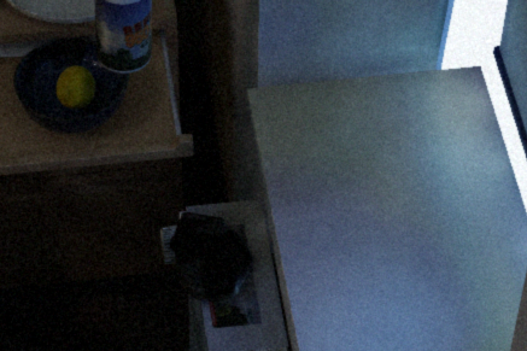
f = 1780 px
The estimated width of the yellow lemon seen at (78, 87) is 0.2 feet.
